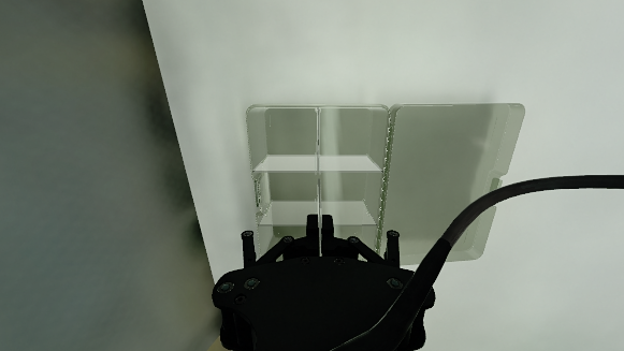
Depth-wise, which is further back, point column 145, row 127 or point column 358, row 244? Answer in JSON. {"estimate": "point column 145, row 127"}
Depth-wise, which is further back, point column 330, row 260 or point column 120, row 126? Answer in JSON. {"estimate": "point column 120, row 126"}
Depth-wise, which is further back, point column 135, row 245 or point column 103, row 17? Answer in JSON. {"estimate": "point column 135, row 245"}
